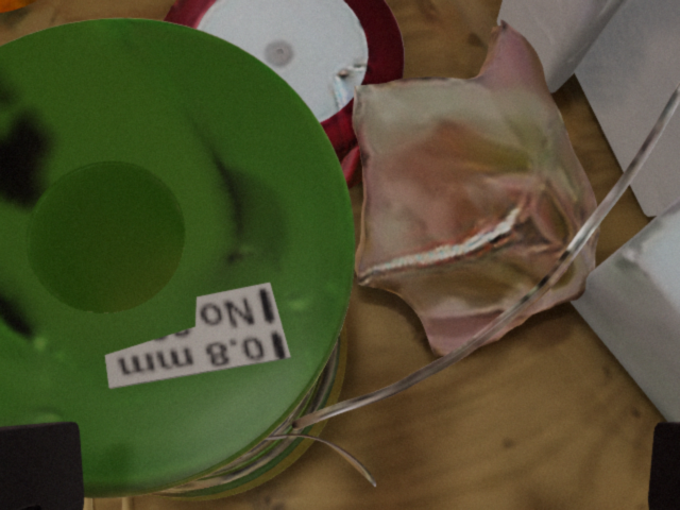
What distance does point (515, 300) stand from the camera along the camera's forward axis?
0.678ft

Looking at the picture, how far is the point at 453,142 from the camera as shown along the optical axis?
211mm

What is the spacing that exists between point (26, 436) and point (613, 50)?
0.720 ft

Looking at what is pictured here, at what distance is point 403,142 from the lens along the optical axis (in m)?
0.215

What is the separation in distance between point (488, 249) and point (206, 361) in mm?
96

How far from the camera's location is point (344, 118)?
0.233 metres

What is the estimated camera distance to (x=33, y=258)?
0.146 meters

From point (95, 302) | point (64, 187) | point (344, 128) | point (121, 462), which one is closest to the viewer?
point (121, 462)

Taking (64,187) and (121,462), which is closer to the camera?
(121,462)

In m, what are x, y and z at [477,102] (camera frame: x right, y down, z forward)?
(0.041, -0.045, 0.218)

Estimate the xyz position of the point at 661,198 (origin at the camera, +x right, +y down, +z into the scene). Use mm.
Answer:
(107, -19, 243)

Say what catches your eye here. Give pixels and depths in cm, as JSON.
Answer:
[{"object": "wire spool", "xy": [123, 332], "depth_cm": 14.0}]

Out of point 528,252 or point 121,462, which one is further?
point 528,252

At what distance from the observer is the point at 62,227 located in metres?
0.161

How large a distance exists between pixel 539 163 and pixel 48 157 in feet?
0.437

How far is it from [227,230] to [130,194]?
1.30 inches

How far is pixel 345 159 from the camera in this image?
0.237 metres

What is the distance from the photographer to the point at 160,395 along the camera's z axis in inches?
5.37
